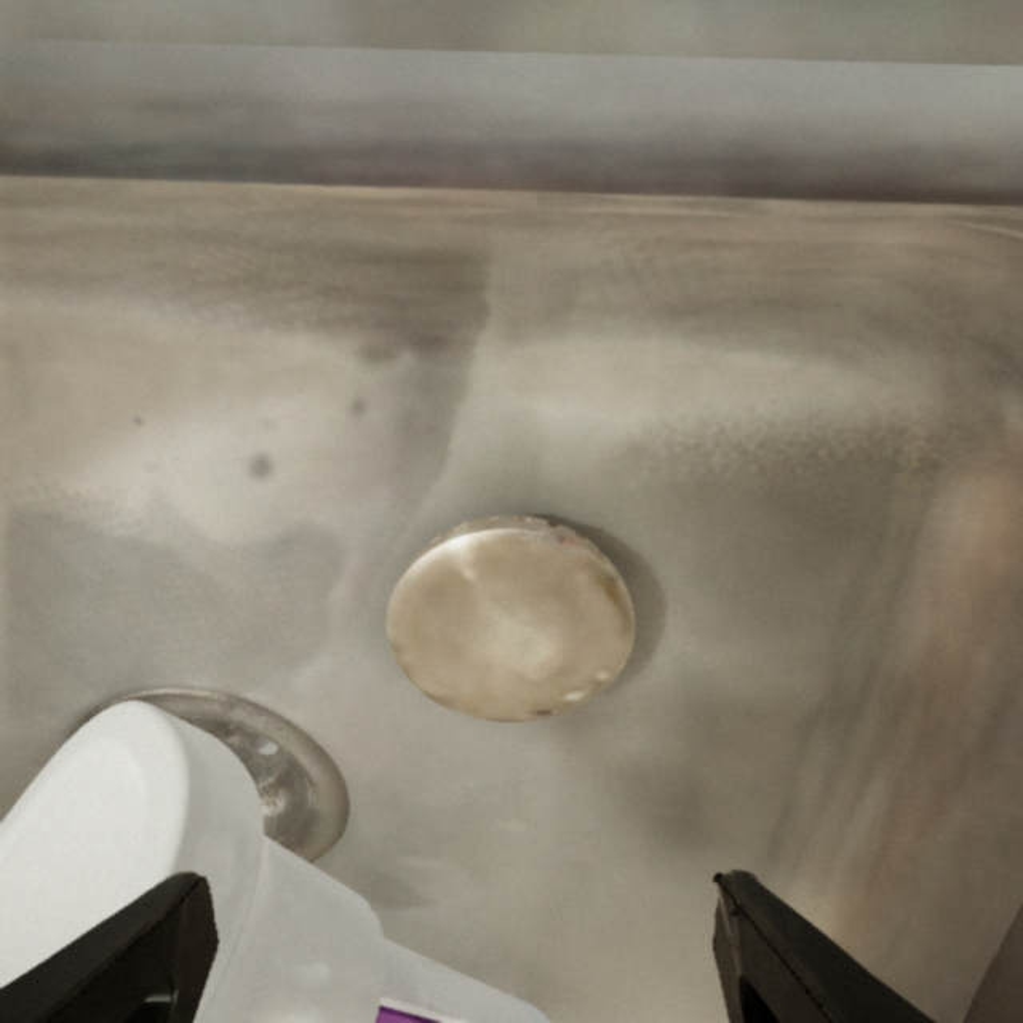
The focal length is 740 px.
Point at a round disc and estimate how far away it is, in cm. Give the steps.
Location: (501, 652)
Edges: (386, 618), (634, 618)
Size in pixels = 634 − 386 = 248 px
Actual size ≈ 5.7 cm
Distance from the camera = focal length × actual size ÷ size in pixels = 740 × 5.7 ÷ 248 = 17.0 cm
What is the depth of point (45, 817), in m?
0.203
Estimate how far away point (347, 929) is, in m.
0.204
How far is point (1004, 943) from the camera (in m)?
0.186
